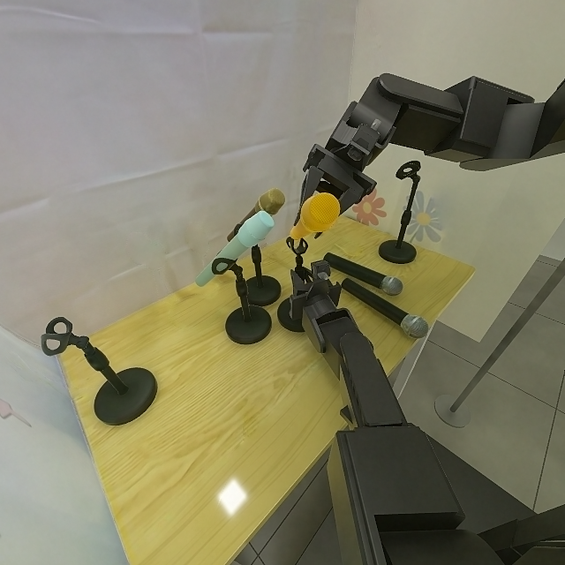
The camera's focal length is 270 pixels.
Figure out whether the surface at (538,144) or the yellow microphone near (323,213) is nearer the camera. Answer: the yellow microphone near (323,213)
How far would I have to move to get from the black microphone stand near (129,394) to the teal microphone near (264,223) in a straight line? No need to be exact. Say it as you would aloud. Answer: forty centimetres
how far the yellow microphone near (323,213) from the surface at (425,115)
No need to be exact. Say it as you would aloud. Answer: twenty-six centimetres
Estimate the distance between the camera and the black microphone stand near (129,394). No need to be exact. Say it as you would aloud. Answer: fifty-one centimetres
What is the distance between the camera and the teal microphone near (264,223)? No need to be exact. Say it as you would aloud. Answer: forty-five centimetres
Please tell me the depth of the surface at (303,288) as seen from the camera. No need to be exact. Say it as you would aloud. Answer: fifty-two centimetres
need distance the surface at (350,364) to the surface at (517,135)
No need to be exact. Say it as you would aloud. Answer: forty-seven centimetres
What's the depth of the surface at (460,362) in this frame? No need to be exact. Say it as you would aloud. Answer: one hundred thirty-seven centimetres
